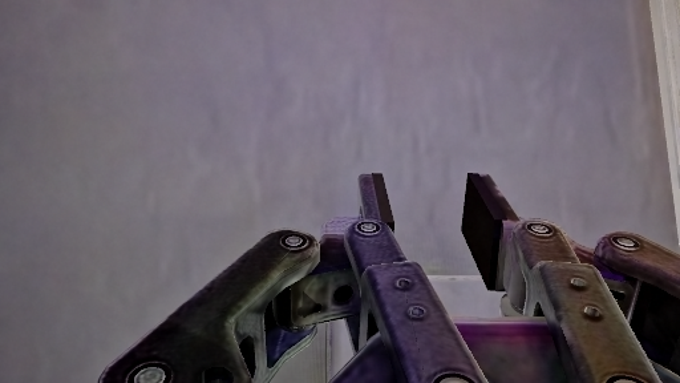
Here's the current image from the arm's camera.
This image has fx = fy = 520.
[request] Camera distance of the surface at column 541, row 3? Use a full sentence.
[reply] The camera sees the surface at column 541, row 3 at a depth of 25 centimetres.
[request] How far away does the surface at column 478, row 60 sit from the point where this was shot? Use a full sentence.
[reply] In camera coordinates, the surface at column 478, row 60 has a depth of 24 centimetres.
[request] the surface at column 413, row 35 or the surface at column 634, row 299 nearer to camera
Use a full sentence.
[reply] In this photo, of the surface at column 413, row 35 and the surface at column 634, row 299, the one closer to the camera is the surface at column 634, row 299.
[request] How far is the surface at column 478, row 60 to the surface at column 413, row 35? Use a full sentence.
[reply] The surface at column 413, row 35 lies at a distance from the surface at column 478, row 60 of about 3 centimetres.
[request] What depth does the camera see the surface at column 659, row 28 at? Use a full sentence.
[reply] The z-distance from the camera to the surface at column 659, row 28 is 175 centimetres.
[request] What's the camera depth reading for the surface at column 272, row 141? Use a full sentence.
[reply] In this image, the depth of the surface at column 272, row 141 is roughly 22 centimetres.
